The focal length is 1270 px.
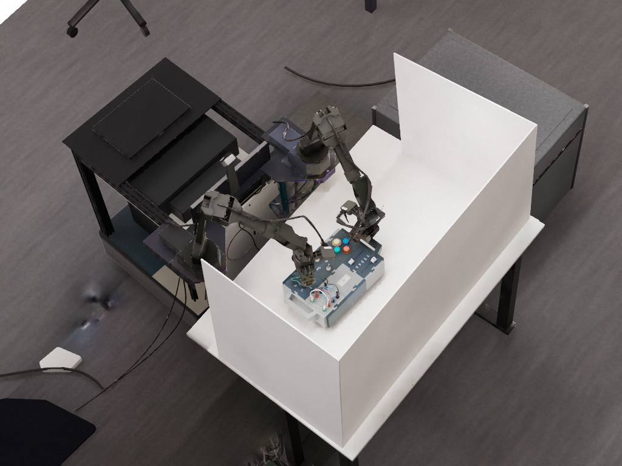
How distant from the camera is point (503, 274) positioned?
14.946 feet

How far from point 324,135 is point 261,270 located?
612mm

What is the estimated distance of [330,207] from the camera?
475.9 centimetres

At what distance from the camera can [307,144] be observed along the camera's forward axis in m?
4.57

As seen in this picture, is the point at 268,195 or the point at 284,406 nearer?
the point at 284,406

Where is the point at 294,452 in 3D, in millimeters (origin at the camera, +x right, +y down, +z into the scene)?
(-61, 841, 4842)

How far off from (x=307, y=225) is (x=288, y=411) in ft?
2.47

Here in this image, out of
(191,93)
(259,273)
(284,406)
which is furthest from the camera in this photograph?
(191,93)

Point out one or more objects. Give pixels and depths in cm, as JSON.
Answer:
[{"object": "cart", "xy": [140, 130], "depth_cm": 484.0}]

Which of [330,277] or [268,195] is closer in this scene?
[330,277]

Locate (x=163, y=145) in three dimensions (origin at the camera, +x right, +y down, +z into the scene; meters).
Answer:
(-0.560, -0.333, 4.815)

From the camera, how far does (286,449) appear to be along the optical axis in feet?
15.95

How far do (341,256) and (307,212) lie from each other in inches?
11.68

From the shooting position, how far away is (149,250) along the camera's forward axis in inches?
181.78

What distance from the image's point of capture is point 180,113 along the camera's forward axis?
487.1 cm

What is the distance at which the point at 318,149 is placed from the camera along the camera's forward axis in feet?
15.31

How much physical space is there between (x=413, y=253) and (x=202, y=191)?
0.84m

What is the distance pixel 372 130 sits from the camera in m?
4.94
